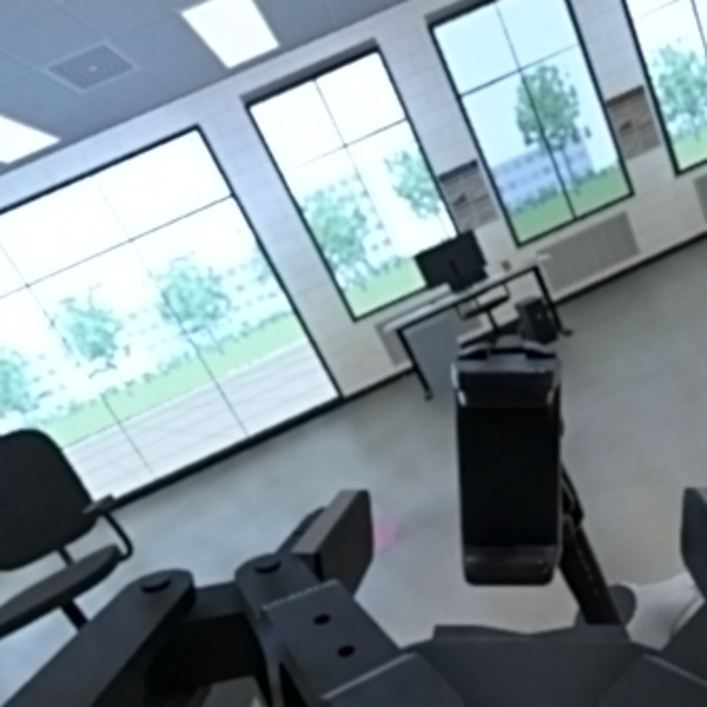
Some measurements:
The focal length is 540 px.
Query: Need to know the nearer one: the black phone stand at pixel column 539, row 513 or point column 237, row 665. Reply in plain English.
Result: Should be point column 237, row 665.
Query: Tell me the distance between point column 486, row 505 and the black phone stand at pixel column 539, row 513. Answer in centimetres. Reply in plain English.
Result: It comes to 2.0 cm.
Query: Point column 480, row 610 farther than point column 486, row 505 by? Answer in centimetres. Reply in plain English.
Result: Around 134.7 cm deeper.
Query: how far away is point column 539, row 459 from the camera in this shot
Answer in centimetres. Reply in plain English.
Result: The camera is 17.9 cm from point column 539, row 459.
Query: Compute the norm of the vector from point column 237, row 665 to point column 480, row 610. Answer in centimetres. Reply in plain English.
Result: approx 168.7 cm
